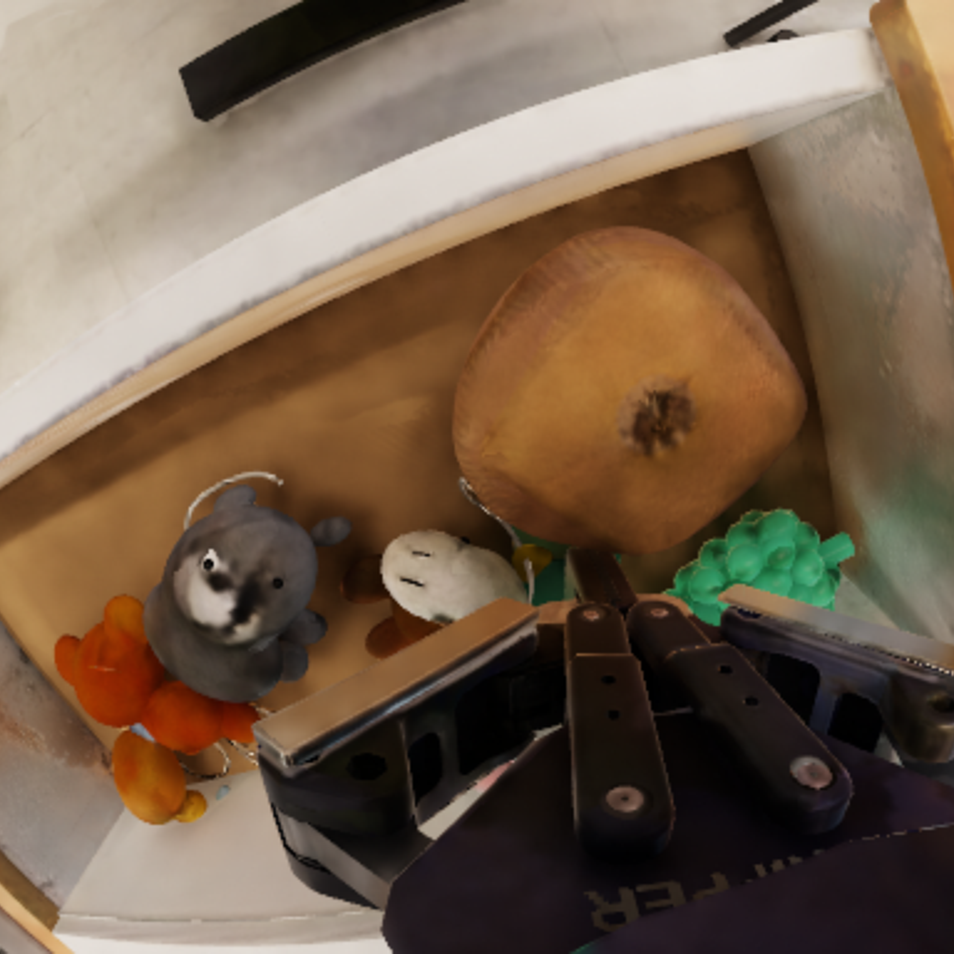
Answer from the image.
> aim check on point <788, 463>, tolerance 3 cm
No.
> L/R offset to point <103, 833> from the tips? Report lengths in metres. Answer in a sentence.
With respect to the gripper tips, the lateral displacement of point <103, 833> is 0.201 m left.
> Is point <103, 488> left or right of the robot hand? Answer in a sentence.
Compared with the jaws, point <103, 488> is off to the left.
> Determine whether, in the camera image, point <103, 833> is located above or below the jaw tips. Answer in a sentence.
In the camera image, point <103, 833> is below the jaw tips.
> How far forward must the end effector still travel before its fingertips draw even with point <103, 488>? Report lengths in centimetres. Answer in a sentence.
The fingertips would draw even with point <103, 488> after a forward move of 3.1 cm.
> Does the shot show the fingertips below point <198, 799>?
No.
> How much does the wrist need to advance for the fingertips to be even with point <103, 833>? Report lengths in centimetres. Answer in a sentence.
Along the gripper's pointing direction, point <103, 833> lies ahead of the fingertips by 1.2 cm.
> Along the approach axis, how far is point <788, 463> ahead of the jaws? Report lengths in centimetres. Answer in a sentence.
Along the tool axis, point <788, 463> sits beyond the tool tip by 2.6 cm.
